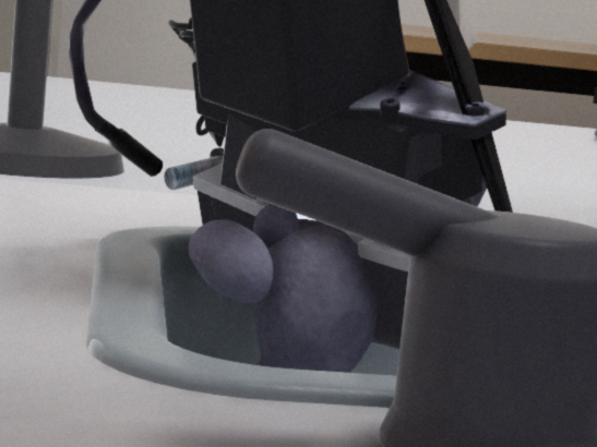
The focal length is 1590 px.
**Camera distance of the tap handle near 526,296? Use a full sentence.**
The camera is separated from the tap handle near 526,296 by 26 cm.

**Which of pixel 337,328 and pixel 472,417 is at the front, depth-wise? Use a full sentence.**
Comparing pixel 337,328 and pixel 472,417, the smaller distance from the camera belongs to pixel 472,417.

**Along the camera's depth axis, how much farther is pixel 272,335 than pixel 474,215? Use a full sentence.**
Taking pixel 474,215 as the reference, pixel 272,335 is farther away by 12 cm.

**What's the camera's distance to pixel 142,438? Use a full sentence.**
Pixel 142,438 has a depth from the camera of 27 cm.

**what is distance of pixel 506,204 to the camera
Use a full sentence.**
From the lens, pixel 506,204 is about 37 cm away.

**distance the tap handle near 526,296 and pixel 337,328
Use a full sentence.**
Measured point to point, the tap handle near 526,296 and pixel 337,328 are 13 cm apart.

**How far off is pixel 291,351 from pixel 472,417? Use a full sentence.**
As the crow flies, pixel 472,417 to pixel 291,351 is 13 cm.

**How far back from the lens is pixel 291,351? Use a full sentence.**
The photo places pixel 291,351 at a depth of 39 cm.

